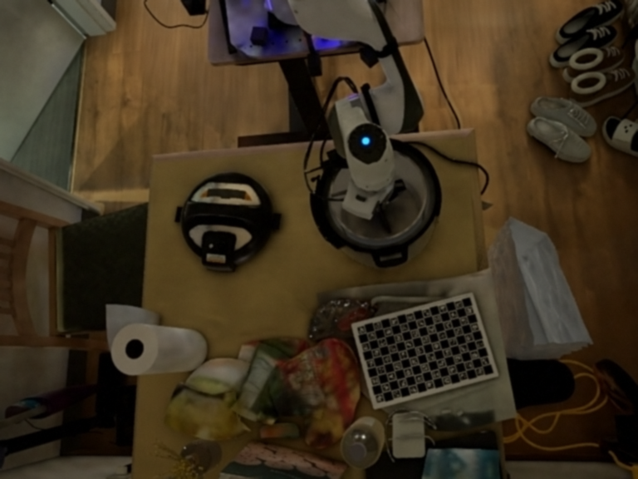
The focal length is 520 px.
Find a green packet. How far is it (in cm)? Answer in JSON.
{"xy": [261, 403], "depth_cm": 124.8}
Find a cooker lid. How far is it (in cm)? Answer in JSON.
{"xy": [238, 230], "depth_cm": 136.2}
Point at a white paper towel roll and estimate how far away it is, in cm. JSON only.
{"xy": [139, 349], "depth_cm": 115.0}
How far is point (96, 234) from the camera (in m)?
1.818
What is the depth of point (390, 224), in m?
1.274
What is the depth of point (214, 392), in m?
1.284
